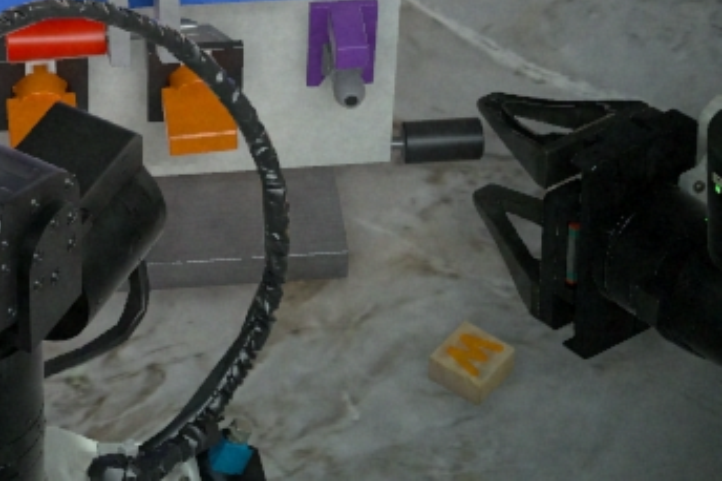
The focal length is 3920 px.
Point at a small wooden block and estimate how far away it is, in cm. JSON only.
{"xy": [473, 366], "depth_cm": 178.3}
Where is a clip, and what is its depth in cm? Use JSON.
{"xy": [341, 32], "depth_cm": 170.2}
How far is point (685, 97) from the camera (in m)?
1.930
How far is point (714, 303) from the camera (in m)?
1.632
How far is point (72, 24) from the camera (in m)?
1.537
